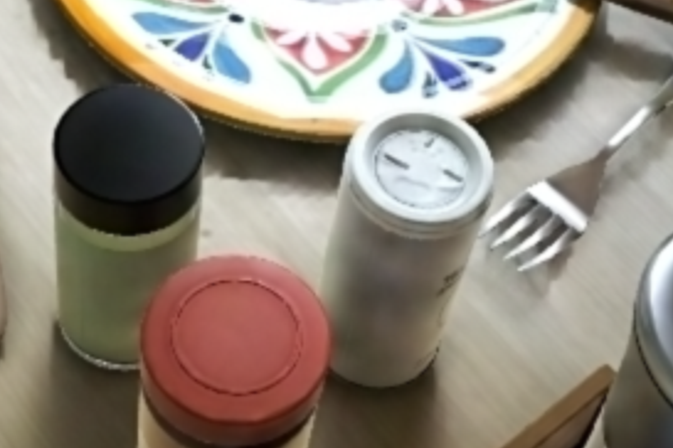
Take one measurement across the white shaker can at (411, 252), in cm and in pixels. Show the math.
Real span ≈ 4.7 cm
Opposite edges: (330, 226), (463, 270)
Apparent span = √((463 - 330)² + (270 - 226)²) = 140 px
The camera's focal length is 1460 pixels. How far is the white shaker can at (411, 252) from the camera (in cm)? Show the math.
Distance = focal length · real span / apparent span = 1460 · 4.7 / 140 = 49.0 cm
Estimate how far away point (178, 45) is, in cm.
61.8
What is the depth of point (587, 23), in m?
0.65
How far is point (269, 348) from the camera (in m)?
0.42
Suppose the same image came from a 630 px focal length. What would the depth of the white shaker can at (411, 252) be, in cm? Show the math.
Distance = focal length · real span / apparent span = 630 · 4.7 / 140 = 21.1 cm
